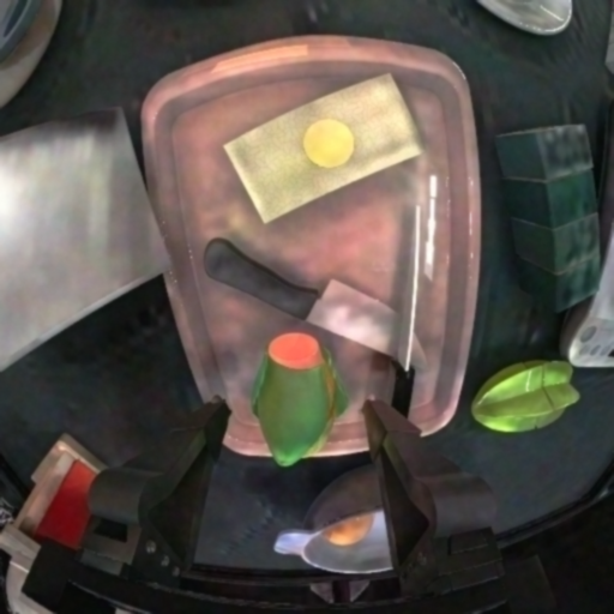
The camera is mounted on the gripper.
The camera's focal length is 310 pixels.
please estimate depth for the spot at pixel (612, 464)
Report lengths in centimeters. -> It's roughly 26.4 centimeters from the lens.
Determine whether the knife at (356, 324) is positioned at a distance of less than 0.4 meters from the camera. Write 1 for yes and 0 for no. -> 1
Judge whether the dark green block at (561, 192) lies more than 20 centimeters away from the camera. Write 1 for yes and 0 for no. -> 0
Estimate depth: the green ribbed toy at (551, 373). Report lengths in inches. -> 6.0 inches, roughly.
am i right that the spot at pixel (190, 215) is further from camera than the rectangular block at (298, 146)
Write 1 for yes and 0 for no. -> 1
